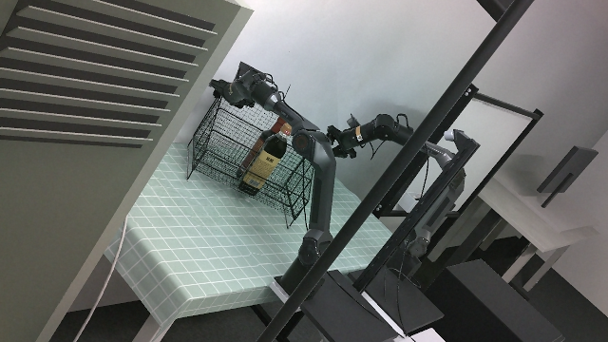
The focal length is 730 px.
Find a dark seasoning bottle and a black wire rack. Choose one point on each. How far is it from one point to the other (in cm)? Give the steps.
Dark seasoning bottle: pixel (272, 159), depth ≈ 212.5 cm
Black wire rack: pixel (199, 126), depth ≈ 226.7 cm
Gap across the image ≈ 25.3 cm
Depth gap = 226.7 - 212.5 = 14.2 cm
Total distance = √(gap across the image² + depth gap²) = √(25.3² + 14.2²) = 29.0 cm
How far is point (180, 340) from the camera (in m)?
2.746
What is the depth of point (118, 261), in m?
1.727
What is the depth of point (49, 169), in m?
1.331
